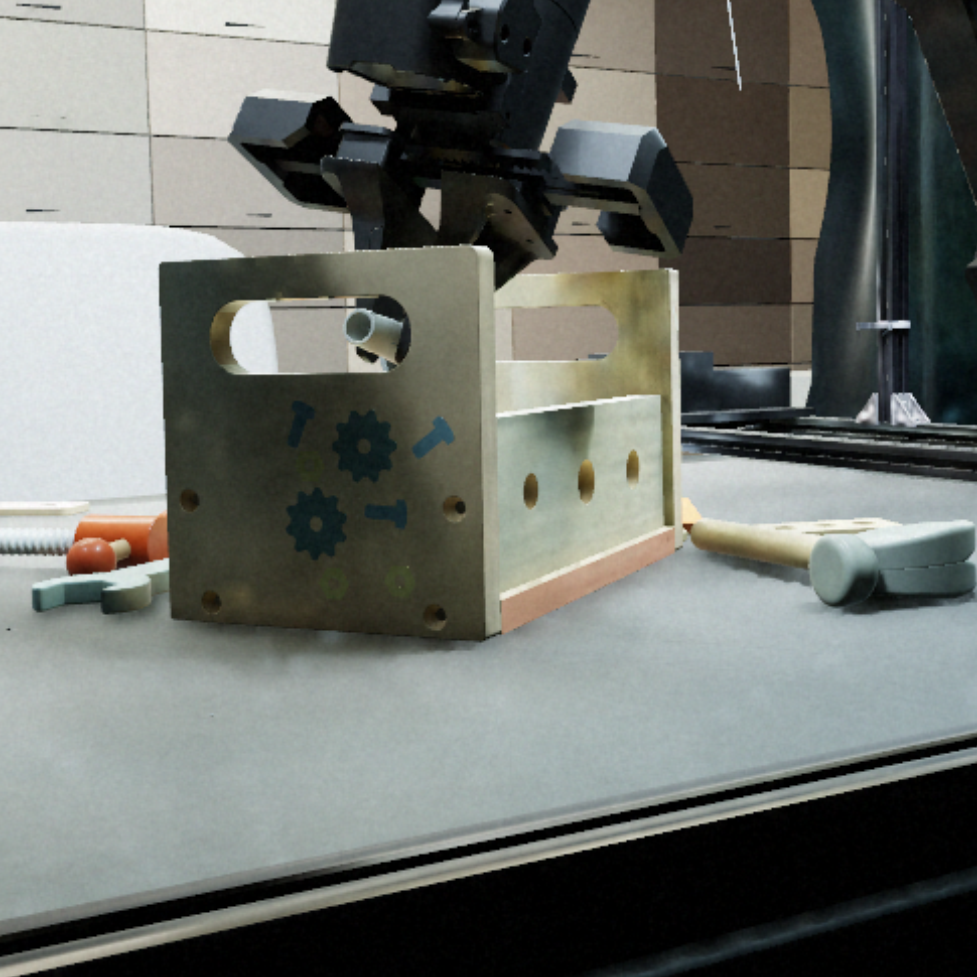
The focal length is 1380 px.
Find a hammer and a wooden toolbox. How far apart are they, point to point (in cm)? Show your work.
Hammer: pixel (905, 569), depth ~ 48.5 cm
Wooden toolbox: pixel (474, 516), depth ~ 44.1 cm
Gap across the image ~ 15.1 cm
Depth gap = 48.5 - 44.1 = 4.4 cm
Total distance = sqrt(gap across the image**2 + depth gap**2) = sqrt(15.1**2 + 4.4**2) = 15.7 cm
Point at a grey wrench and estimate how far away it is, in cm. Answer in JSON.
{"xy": [135, 595], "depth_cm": 51.0}
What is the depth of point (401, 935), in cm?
19.8
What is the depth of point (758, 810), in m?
0.23
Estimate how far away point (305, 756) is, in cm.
32.6
